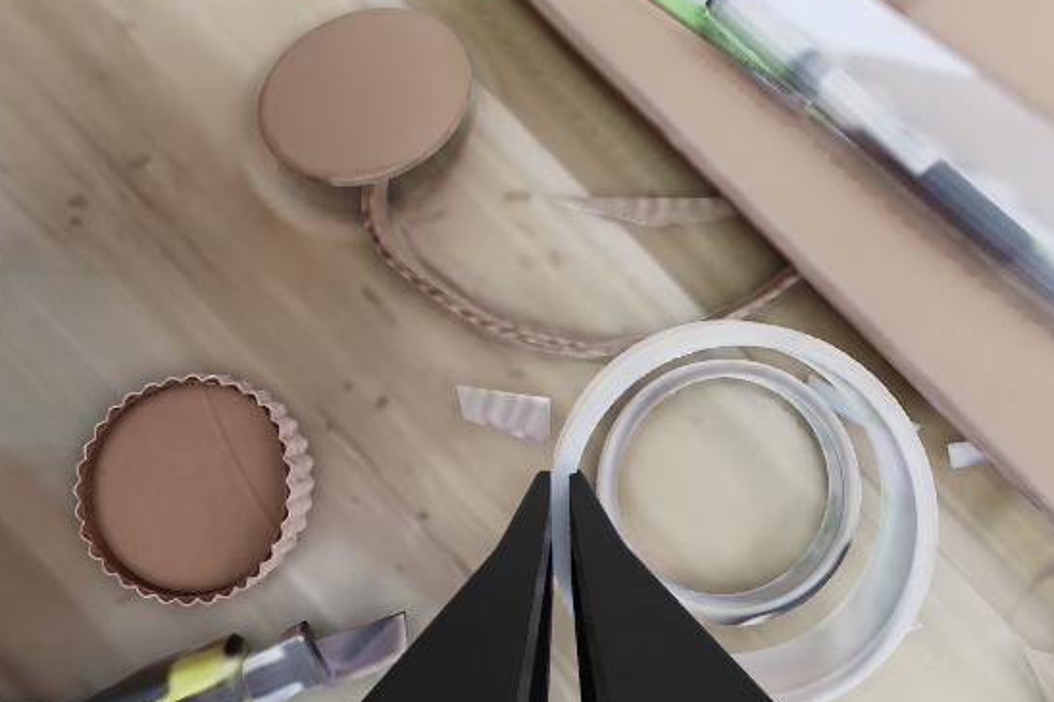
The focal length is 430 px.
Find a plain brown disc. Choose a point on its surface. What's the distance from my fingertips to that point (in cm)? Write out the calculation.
Where the fingertips would meet: at (560, 493), depth ~ 10.7 cm
Plain brown disc: at (354, 72), depth ~ 15.1 cm
Forward = object depth - fingertip depth = 15.1 - 10.7 = 4.4 cm
Right of the fingertips ~ -7.3 cm
Down from the fingertips ~ -13.2 cm
Total distance = sqrt(forward**2 + right**2 + down**2) = sqrt(4.4**2 + (-7.3)**2 + (-13.2)**2) = 15.7 cm
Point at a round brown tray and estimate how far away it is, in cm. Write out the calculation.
Location: (191, 514)
Edges: (73, 490), (311, 490)
Span in pixels = 311 - 73 = 238 px
Physical span ~ 8.2 cm
Distance = focal length * physical span / span in pixels = 430 * 8.2 / 238 = 14.8 cm
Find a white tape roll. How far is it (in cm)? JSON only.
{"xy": [903, 533], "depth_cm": 10.5}
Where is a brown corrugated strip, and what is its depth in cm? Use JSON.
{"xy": [377, 210], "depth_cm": 15.0}
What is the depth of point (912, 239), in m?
0.14
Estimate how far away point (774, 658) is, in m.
0.11
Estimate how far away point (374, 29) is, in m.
0.16
